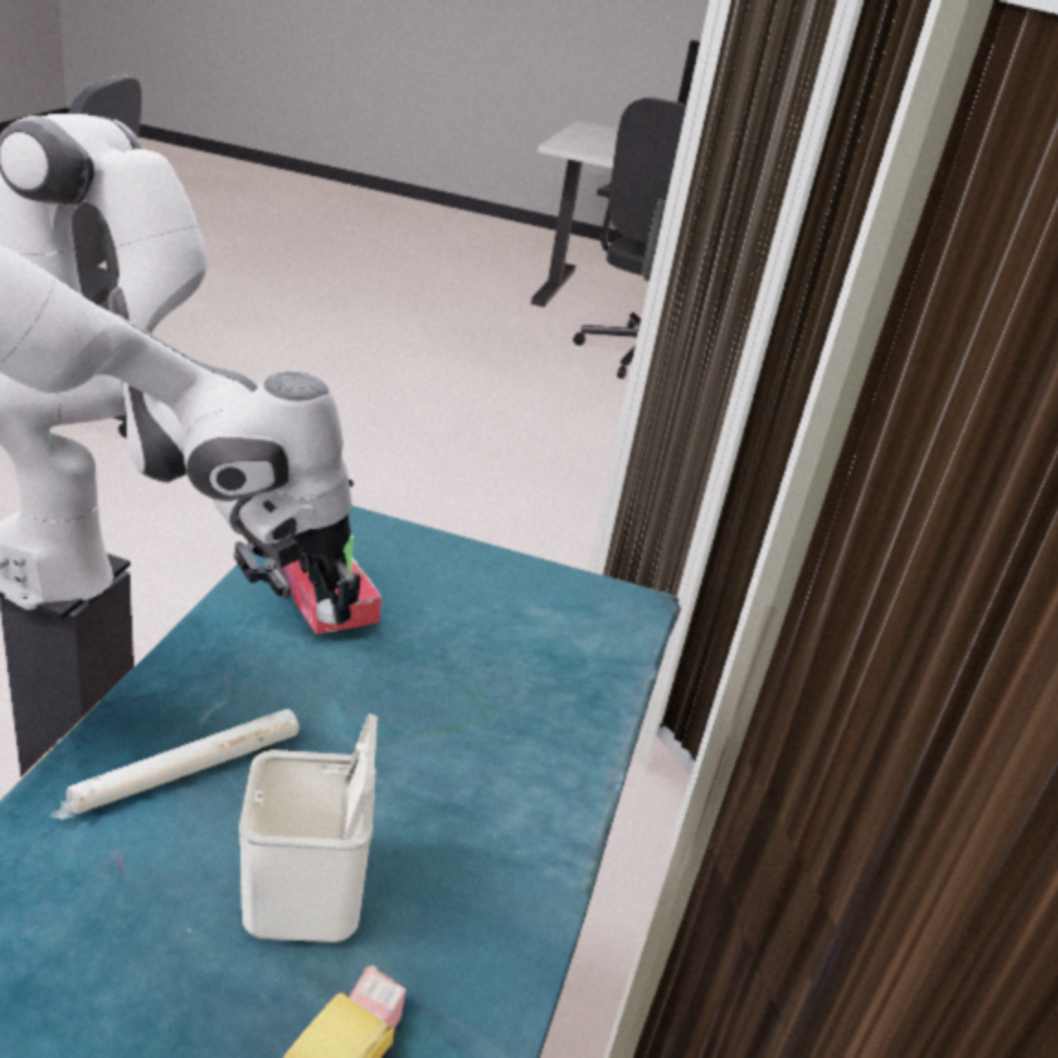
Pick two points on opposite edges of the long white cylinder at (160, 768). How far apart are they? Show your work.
Real span: about 31.2 cm
Edges: (60, 805), (297, 719)
Span in pixels = sqrt((297 - 60)^2 + (805 - 719)^2) = 252 px
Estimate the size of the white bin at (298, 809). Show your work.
Real span: about 20.6 cm
Edges: (302, 940), (308, 753)
Span in pixels = sqrt((308 - 302)^2 + (940 - 753)^2) = 187 px
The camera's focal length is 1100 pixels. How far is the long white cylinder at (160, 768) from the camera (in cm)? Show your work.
Depth = focal length * real span / span in pixels = 1100 * 31.2 / 252 = 136.2 cm
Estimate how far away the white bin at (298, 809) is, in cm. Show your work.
Depth = focal length * real span / span in pixels = 1100 * 20.6 / 187 = 121.2 cm
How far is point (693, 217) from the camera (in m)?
2.40
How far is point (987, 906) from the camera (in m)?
1.02
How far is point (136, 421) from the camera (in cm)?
144.1
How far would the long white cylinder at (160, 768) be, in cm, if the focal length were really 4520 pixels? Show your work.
Depth = focal length * real span / span in pixels = 4520 * 31.2 / 252 = 559.6 cm
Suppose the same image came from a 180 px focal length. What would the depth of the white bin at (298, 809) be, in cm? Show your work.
Depth = focal length * real span / span in pixels = 180 * 20.6 / 187 = 19.8 cm
